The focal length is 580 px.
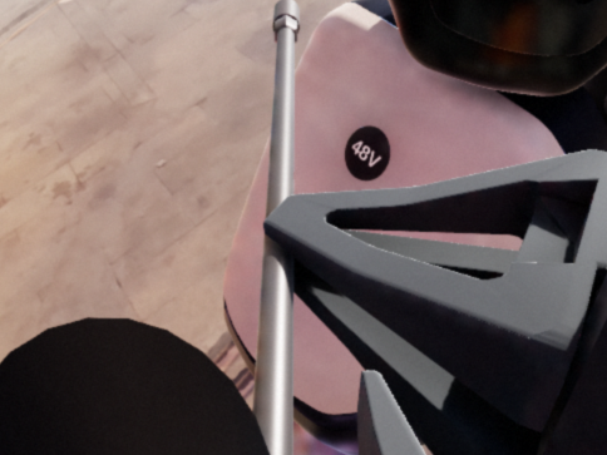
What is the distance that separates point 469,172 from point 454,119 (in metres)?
0.04

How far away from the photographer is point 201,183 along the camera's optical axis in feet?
6.59

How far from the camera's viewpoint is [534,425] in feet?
0.32

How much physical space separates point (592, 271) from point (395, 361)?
0.04 meters

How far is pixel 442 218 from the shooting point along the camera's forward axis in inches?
5.50

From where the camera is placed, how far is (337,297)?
0.14 m

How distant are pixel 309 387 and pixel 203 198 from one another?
1.43 metres

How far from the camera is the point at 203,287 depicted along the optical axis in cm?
170.1

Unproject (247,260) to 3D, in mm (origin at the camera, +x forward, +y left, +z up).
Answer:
(632, 61, -36)

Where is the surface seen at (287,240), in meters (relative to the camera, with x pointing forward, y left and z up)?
(0.137, 0.004, -0.003)

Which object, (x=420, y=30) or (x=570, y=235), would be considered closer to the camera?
(x=570, y=235)

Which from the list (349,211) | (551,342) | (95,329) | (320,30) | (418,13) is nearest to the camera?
(95,329)

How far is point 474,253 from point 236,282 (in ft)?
1.69

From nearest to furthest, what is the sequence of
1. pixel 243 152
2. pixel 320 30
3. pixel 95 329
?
pixel 95 329 < pixel 320 30 < pixel 243 152

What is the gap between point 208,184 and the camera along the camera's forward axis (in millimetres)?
1990

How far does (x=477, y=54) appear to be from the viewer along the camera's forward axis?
39.9 cm

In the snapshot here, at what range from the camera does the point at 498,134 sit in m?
0.44

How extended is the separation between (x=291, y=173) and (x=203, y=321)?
4.935ft

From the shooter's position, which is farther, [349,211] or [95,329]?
[349,211]

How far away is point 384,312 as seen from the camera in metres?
0.12

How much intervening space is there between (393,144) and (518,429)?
0.40 metres

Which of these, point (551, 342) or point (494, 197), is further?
point (494, 197)

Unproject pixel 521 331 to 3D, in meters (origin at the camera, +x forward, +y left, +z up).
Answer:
(0.091, -0.034, -0.016)
